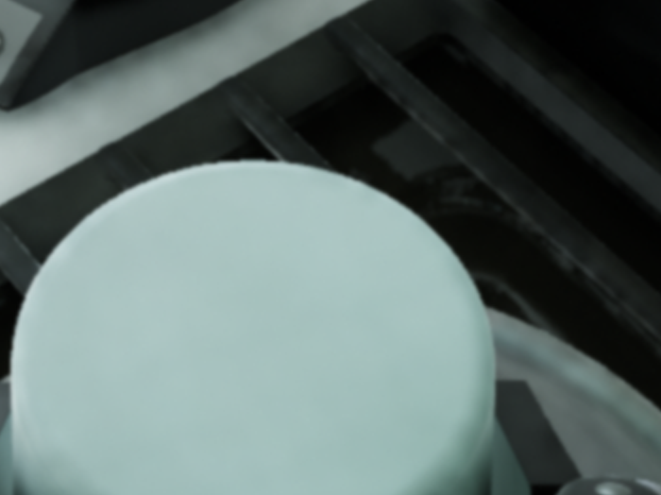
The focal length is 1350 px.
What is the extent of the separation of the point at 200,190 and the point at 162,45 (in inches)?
14.95

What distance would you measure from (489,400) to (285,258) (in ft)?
0.096

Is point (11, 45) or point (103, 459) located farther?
point (11, 45)

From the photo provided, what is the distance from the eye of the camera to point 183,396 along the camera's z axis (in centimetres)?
14.9

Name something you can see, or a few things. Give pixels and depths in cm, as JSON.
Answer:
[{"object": "stove grate", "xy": [447, 13], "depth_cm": 51.7}]

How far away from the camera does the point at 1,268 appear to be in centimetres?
43.0

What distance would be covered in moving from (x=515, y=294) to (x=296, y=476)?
35.4 centimetres

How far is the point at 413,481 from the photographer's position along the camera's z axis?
0.472 feet

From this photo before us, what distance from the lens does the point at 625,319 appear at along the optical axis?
0.486 meters

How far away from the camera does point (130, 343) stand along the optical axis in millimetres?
152

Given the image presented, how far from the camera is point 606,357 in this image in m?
0.477

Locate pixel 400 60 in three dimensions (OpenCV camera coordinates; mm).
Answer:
(26, -69, 510)

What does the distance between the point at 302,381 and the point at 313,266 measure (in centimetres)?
1.6

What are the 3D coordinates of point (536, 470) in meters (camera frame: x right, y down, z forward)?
(0.024, 0.026, 0.160)

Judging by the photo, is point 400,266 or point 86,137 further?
point 86,137

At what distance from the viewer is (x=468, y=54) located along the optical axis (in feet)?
1.688

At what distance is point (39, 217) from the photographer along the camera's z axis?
445 millimetres

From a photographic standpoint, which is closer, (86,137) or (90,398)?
(90,398)
